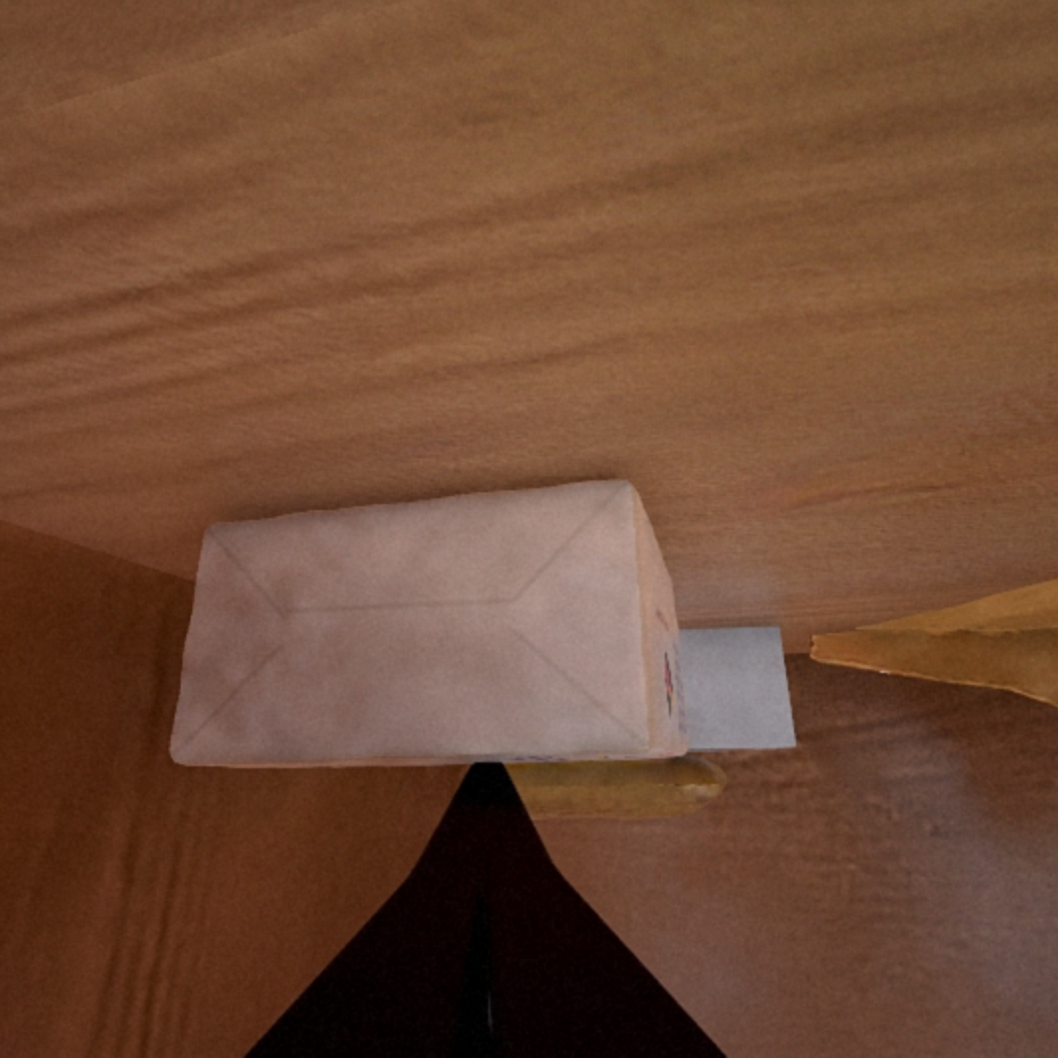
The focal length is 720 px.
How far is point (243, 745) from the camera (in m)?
0.100
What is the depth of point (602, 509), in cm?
9.9
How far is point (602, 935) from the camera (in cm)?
6.2
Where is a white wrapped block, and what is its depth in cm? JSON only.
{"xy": [584, 574], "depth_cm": 9.7}
